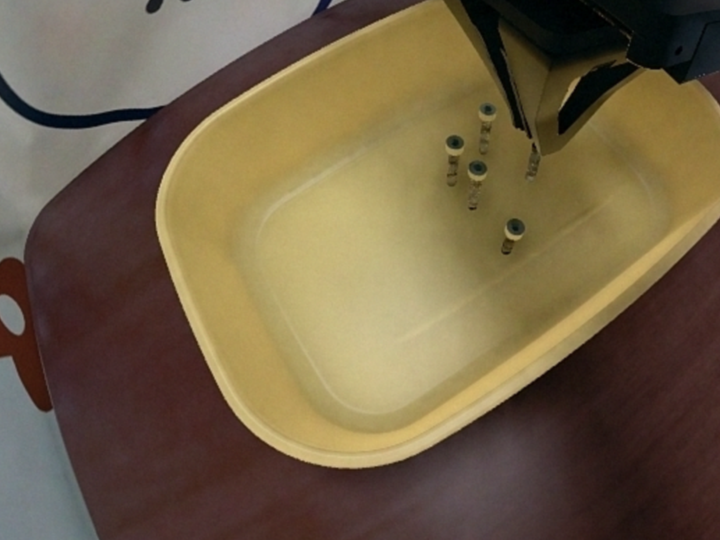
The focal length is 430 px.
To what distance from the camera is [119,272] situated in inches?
9.07

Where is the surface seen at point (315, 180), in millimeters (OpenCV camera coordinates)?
(-23, -48, 226)

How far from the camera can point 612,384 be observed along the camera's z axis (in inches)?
6.50

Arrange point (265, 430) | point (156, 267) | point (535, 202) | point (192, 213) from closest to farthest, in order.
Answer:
1. point (265, 430)
2. point (192, 213)
3. point (535, 202)
4. point (156, 267)

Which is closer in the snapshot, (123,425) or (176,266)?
(176,266)

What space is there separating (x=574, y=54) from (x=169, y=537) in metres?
0.25

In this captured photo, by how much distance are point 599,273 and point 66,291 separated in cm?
30.9

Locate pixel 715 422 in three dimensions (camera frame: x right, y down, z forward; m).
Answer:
(0.173, 0.067, 0.147)

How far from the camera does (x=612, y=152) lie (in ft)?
0.67

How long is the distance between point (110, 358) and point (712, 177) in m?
0.32

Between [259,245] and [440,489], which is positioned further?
[259,245]

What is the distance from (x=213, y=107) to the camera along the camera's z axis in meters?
0.27

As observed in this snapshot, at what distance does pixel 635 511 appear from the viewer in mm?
141

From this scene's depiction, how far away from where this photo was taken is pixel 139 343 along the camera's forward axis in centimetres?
21.0

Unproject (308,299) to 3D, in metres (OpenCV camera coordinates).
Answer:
(-0.024, 0.014, 0.201)

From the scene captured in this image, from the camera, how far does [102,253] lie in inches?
9.39

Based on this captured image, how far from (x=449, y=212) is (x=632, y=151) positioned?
0.373ft

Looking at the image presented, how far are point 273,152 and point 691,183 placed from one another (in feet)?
0.68

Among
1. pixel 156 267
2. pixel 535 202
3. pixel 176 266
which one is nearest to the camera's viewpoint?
pixel 176 266

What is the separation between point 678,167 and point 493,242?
109 millimetres

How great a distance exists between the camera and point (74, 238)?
0.818ft

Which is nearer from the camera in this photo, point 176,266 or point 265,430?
point 265,430

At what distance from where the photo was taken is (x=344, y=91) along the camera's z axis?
0.20 meters
